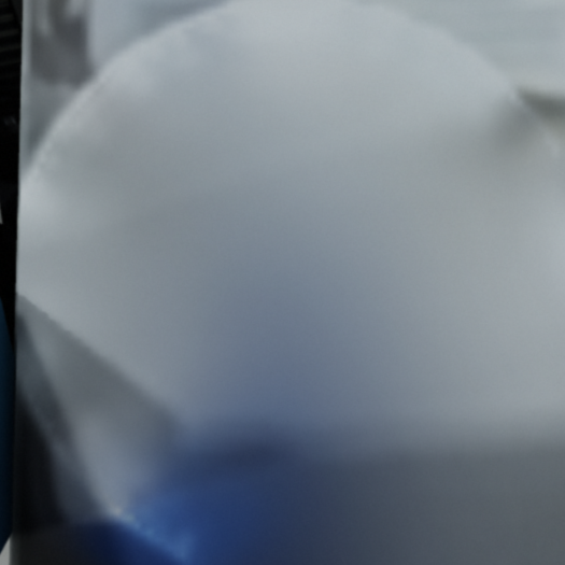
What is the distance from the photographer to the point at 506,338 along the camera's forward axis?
7.8 cm

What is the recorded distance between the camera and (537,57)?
0.08 m

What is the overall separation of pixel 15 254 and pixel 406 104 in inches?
7.28

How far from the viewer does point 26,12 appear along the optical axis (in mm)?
88

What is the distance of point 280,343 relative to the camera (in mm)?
80

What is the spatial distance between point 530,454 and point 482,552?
0.033 ft

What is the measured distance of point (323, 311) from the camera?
80 mm

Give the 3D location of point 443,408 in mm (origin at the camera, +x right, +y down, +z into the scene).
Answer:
(15, 12, 77)

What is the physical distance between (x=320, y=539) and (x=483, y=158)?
1.59 inches

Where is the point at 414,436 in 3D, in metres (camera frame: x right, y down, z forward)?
(0.013, 0.015, 0.077)

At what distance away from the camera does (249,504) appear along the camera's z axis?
7.7cm

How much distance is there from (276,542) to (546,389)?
0.096 ft

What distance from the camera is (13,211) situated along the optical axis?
9.72 inches

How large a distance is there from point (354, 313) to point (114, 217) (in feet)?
0.09

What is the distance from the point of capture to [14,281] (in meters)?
0.24

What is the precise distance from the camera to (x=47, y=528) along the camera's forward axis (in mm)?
78

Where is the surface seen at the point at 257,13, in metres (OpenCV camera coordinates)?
(-0.003, -0.028, 0.086)
